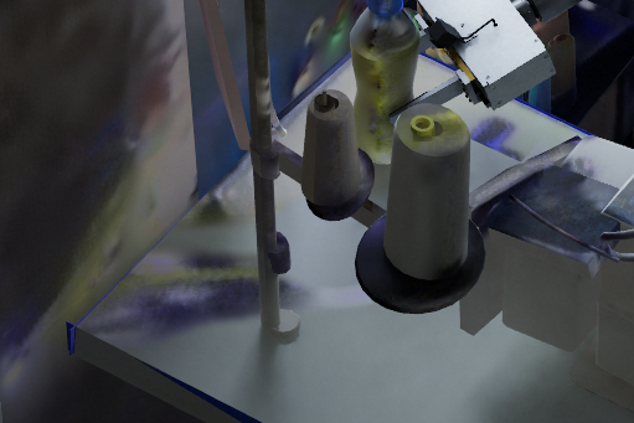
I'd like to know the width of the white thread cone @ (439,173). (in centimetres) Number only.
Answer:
8
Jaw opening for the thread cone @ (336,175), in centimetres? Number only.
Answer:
5
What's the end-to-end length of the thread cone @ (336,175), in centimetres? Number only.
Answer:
12
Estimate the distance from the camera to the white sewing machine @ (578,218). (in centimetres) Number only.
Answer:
426
